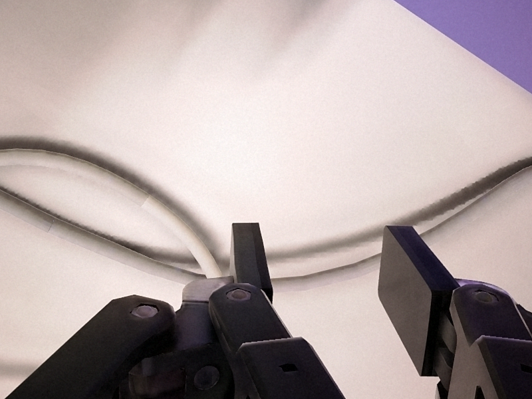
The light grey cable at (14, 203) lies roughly 7.3 in from the fingertips.
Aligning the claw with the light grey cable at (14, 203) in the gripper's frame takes 4.8 in left and 1.4 in down.
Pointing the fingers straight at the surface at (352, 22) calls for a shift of 1.4 in right and 1.9 in up.
